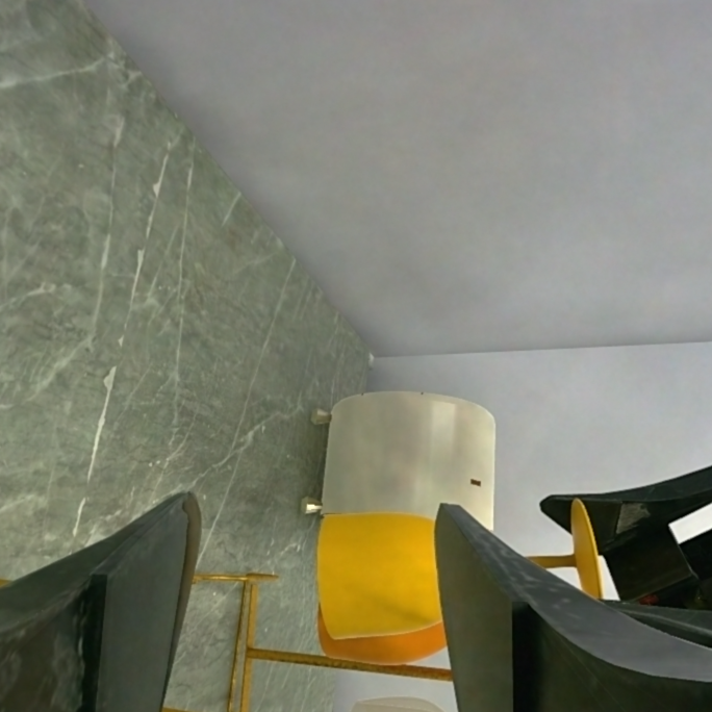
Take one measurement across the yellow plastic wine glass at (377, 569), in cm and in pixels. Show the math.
Actual span ≈ 7.7 cm
Edges: (373, 512), (382, 635)
Span in pixels = √((382 - 373)² + (635 - 512)²) = 123 px
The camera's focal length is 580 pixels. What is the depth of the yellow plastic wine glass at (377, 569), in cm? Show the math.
Distance = focal length × actual span / span in pixels = 580 × 7.7 / 123 = 36.3 cm
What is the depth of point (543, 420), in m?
1.006
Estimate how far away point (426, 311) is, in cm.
95.9
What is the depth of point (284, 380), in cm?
79.1
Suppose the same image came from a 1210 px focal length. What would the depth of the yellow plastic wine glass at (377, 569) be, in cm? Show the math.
Distance = focal length × actual span / span in pixels = 1210 × 7.7 / 123 = 75.7 cm
